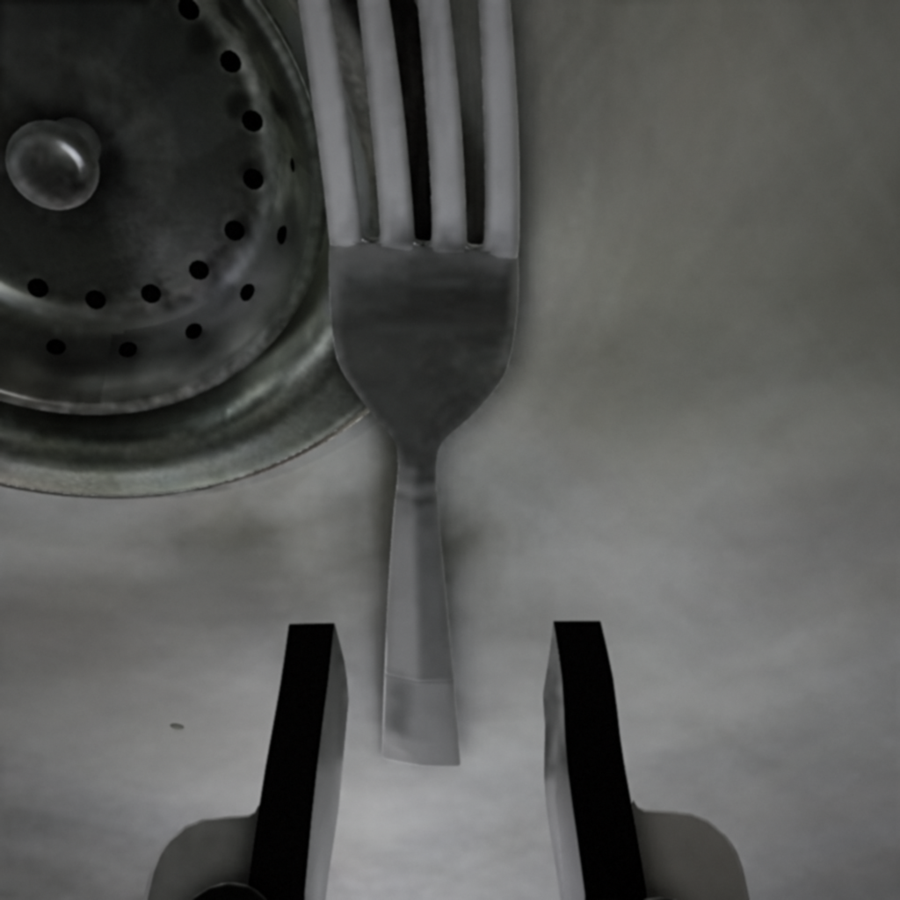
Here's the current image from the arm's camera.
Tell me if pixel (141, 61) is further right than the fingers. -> no
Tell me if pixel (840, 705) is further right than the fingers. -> yes
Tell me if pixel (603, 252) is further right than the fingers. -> yes
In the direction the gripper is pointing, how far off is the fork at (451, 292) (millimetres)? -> approx. 28mm
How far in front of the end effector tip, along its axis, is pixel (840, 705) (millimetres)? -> approx. 38mm
